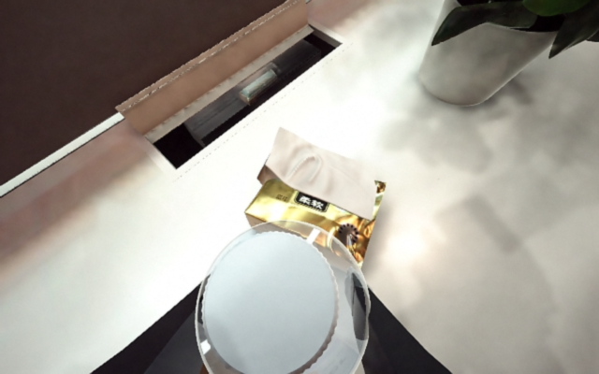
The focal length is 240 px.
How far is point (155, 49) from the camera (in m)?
0.339
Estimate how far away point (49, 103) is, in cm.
29.1
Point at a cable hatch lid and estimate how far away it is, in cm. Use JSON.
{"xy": [168, 98], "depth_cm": 35.9}
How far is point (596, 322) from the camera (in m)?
0.256
